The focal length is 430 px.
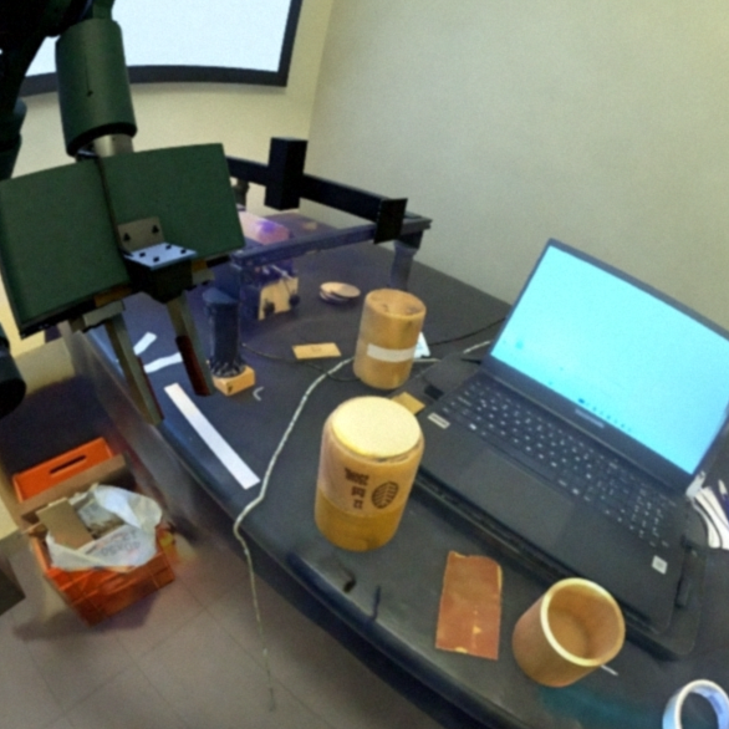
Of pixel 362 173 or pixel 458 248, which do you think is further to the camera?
pixel 362 173

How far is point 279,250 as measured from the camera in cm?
50.0

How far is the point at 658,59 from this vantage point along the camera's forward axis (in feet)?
1.870

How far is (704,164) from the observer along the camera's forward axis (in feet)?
1.963

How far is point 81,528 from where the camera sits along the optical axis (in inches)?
29.57

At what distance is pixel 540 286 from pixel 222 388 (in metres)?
0.482

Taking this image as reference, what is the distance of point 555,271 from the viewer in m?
0.600

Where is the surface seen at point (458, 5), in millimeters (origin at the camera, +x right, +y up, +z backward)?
(206, 890, -787)

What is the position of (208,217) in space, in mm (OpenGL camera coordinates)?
(-96, 91, -244)

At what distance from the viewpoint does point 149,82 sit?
767 millimetres

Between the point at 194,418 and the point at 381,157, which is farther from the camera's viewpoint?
the point at 381,157

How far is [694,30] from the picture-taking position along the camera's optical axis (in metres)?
0.489

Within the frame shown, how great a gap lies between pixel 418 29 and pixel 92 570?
5.074 feet

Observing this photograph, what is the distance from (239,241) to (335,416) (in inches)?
6.35

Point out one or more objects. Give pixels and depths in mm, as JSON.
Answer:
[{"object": "white plastic bag", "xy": [67, 549], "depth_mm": 725}, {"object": "black laptop", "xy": [570, 377], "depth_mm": 566}, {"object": "taped wooden cylinder", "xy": [401, 317], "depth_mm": 550}]

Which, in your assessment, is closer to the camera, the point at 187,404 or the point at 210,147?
the point at 210,147

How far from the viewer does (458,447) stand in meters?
0.487

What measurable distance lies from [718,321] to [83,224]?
1.007 metres
